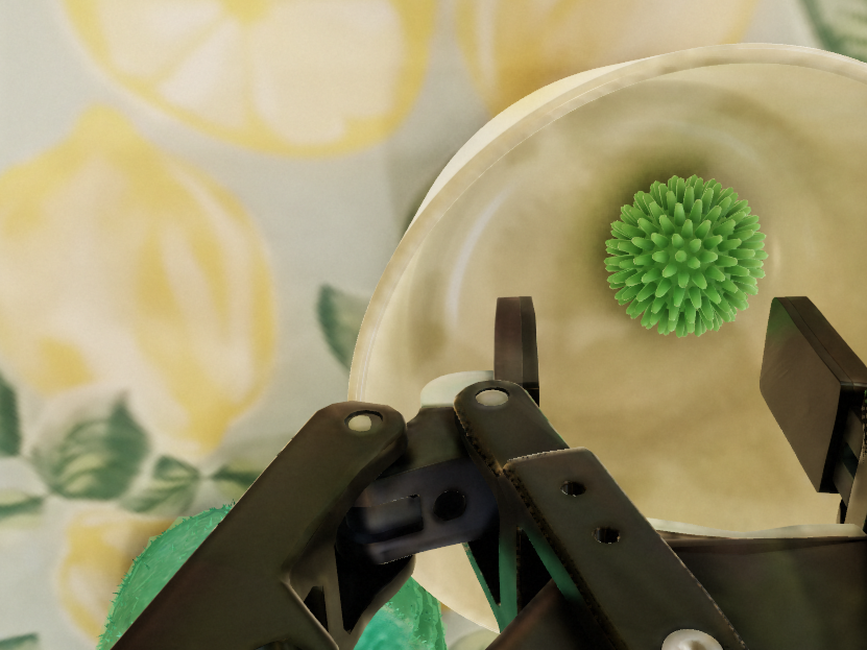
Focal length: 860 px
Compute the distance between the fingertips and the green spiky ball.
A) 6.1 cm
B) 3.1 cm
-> B) 3.1 cm
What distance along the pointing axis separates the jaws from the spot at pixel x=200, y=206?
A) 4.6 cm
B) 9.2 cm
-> A) 4.6 cm
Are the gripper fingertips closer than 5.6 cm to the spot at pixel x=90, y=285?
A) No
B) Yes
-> A) No
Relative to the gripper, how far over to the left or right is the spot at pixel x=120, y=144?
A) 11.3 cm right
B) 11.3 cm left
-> B) 11.3 cm left
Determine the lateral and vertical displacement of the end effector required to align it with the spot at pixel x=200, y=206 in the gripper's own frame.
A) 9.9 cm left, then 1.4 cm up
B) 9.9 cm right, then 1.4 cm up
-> A) 9.9 cm left, then 1.4 cm up
